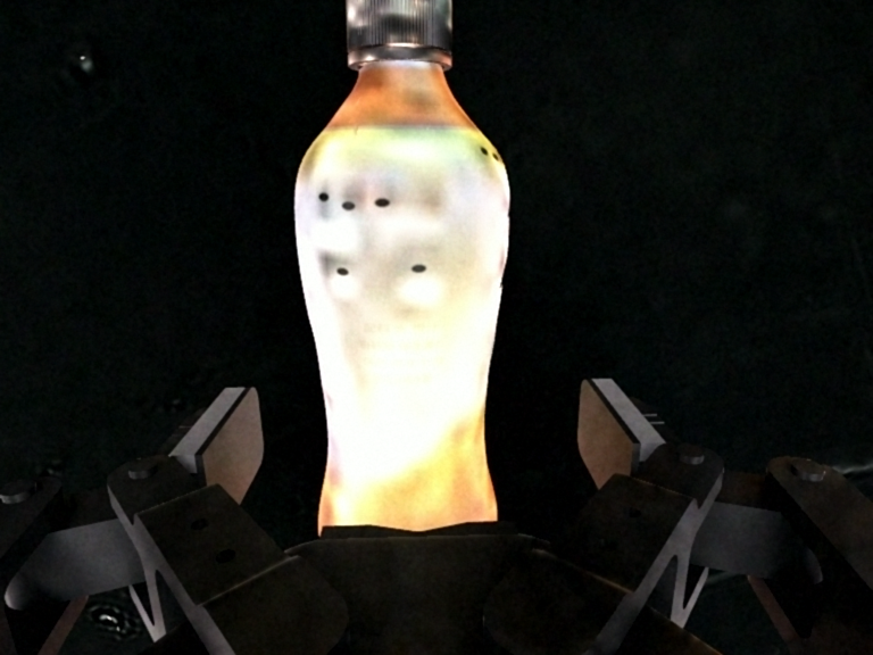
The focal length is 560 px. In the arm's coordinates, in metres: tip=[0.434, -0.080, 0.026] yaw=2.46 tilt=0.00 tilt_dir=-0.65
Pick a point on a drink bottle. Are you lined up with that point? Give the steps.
Drink bottle: at (427, 208)
Where the gripper would land: (420, 388)
Error right in the image ≈ 0.003 m
Error up in the image ≈ 0.054 m
Image right, in the arm's axes = (cos(yaw), sin(yaw)) = (cos(2.46), sin(2.46)) = (-0.777, 0.630)
Image up, in the arm's axes = (-sin(yaw), cos(yaw)) = (-0.630, -0.777)
Move = error right × image right + error up × image up = 0.003 × (-0.777, 0.630) + 0.054 × (-0.630, -0.777) = (-0.036, -0.040) m
New position = tip + move = (0.434, -0.080) + (-0.036, -0.040) = (0.398, -0.120) m
Length of the move = √((-0.036)² + (-0.040)²) = 0.054 m
Lined up (within 0.02 m)? 0.054 ≥ 0.02, so no
